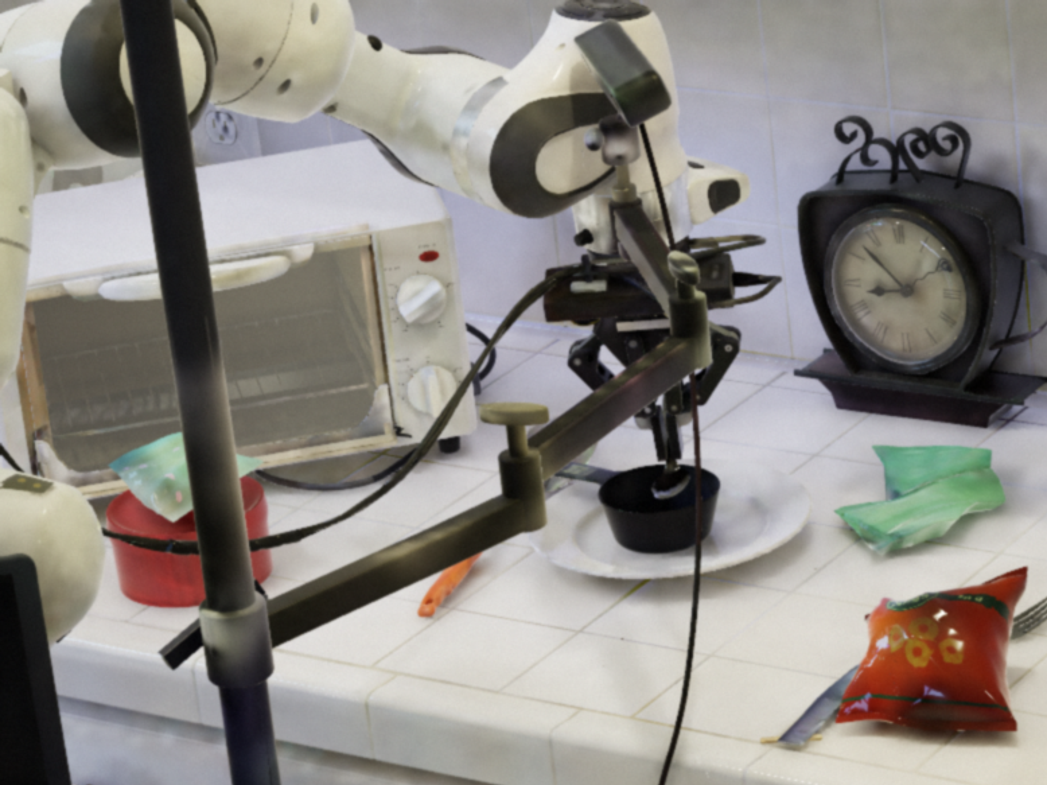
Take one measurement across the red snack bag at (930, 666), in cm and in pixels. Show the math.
Real span ≈ 9.5 cm
Edge pixels: (926, 729), (935, 592)
Span in the image = √((935 − 926)² + (729 − 592)²) = 137 px
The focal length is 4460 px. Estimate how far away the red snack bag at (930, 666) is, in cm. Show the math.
Depth = focal length × real span / span in the image = 4460 × 9.5 / 137 = 309.3 cm
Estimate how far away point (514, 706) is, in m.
3.10
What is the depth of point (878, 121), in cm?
348.2
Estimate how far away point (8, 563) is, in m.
2.47
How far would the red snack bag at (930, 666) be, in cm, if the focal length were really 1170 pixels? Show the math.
Depth = focal length × real span / span in the image = 1170 × 9.5 / 137 = 81.1 cm
